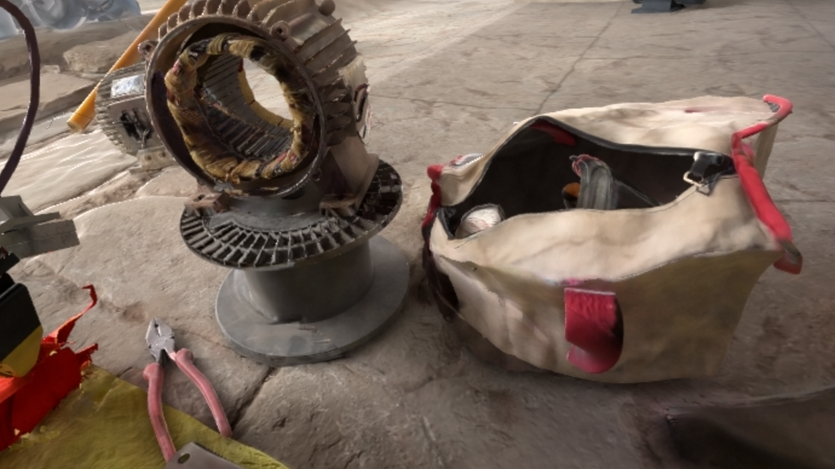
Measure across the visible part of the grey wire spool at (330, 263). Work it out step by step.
True span ≈ 23.9 cm
Endpoints: (218, 292), (396, 246)
Apparent span = sqrt((396 - 218)^2 + (292 - 246)^2) = 184 px
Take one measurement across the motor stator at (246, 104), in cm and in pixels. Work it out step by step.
True span ≈ 20.6 cm
Endpoints: (149, 113), (367, 94)
Apparent span = sqrt((367 - 149)^2 + (113 - 94)^2) = 219 px
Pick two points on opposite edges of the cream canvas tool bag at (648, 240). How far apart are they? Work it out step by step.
True span ≈ 29.7 cm
Endpoints: (422, 256), (791, 230)
Apparent span = sqrt((791 - 422)^2 + (256 - 230)^2) = 370 px
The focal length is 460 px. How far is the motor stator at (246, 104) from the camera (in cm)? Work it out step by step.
Depth = focal length * true span / apparent span = 460 * 20.6 / 219 = 43.3 cm
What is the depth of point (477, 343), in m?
0.47
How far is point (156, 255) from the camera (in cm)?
68.4
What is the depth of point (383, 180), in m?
0.52
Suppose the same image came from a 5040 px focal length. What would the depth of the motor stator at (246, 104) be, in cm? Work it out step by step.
Depth = focal length * true span / apparent span = 5040 * 20.6 / 219 = 474.1 cm
